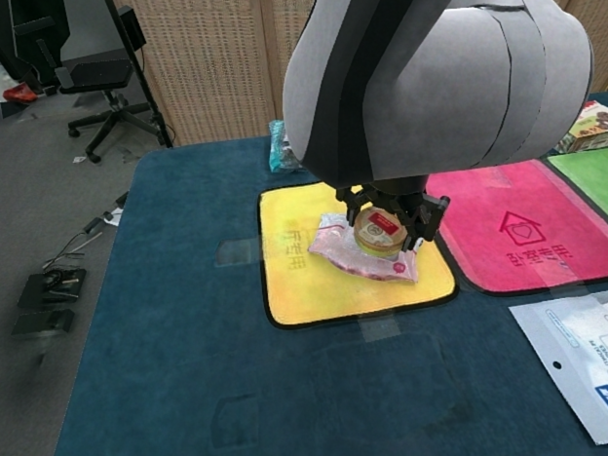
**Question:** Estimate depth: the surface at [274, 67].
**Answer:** ~109.4cm.

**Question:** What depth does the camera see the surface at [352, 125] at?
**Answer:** ~15.7cm.

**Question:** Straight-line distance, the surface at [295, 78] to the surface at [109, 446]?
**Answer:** ~44.4cm.

